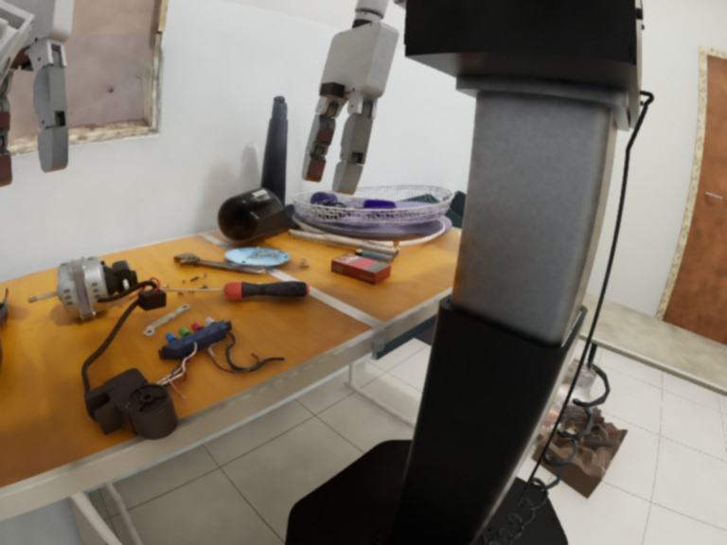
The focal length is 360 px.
In this image, the depth of the white fan guard seen at 401,216 is roughly 39 inches.
Comparing the red cigarette pack seen at 349,269 with the spot at 540,26, the object at greater depth is the red cigarette pack seen at 349,269.
From the viewpoint of this photo, the silver fan motor seen at 78,301 is 15 inches away.
Out of the black motor cover seen at 233,216 and the long screwdriver seen at 240,287, closest to the camera is the long screwdriver.
The scene depth at the control panel seen at 214,329 is 15 inches.
The Euclidean distance from the black motor cover seen at 233,216 to the black switch box seen at 156,410 measures 21 inches.
The camera's distance to the spot at 188,295 comes out to 20 inches.
In this image, the depth of the light blue round plate seen at 239,254 is roughly 26 inches.
